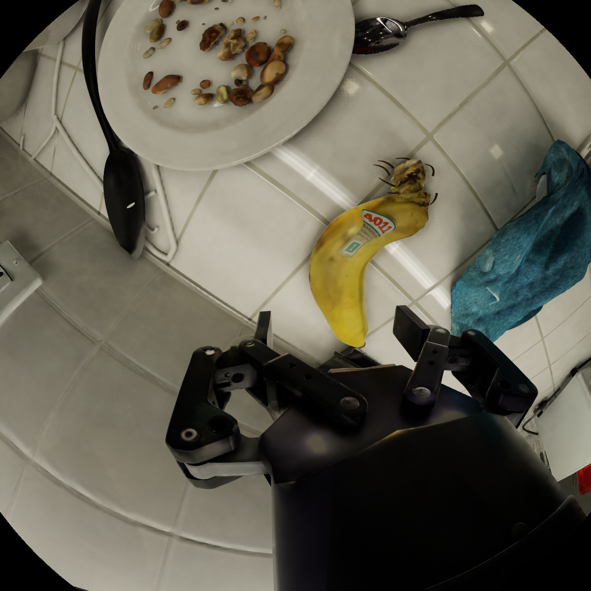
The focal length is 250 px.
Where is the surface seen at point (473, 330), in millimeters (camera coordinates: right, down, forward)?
(98, 19, 114)

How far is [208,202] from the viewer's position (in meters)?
0.203

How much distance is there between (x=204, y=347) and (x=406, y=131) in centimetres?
19.4

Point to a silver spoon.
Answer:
[370,32]

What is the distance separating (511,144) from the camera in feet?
0.419

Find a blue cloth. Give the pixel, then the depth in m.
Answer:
(535, 256), 0.153 m

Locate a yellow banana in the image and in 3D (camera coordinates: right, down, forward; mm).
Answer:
[334, 252], at (30, -33, 191)

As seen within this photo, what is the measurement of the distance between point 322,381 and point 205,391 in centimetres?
4.2

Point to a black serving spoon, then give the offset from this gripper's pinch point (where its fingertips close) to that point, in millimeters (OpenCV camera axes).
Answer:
(127, 223), offset (-200, -88, 41)

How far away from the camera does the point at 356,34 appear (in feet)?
0.338

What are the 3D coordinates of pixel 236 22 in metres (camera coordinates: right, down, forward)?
(-0.042, -0.193, 0.099)

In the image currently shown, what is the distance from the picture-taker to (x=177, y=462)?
0.062m

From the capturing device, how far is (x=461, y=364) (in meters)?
0.114

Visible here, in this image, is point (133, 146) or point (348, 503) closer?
point (348, 503)

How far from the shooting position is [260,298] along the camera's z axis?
26.1 cm

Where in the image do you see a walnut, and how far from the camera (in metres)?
[230,46], 0.106 metres

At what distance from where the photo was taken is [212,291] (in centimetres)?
26.4

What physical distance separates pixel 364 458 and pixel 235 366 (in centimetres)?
8.0

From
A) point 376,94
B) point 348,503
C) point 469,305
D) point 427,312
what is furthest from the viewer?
point 427,312

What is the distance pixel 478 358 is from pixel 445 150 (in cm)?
15.3

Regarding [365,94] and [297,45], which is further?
[365,94]

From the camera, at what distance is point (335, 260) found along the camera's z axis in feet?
0.632

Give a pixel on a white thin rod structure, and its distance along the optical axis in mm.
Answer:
(64, 133), 153 mm
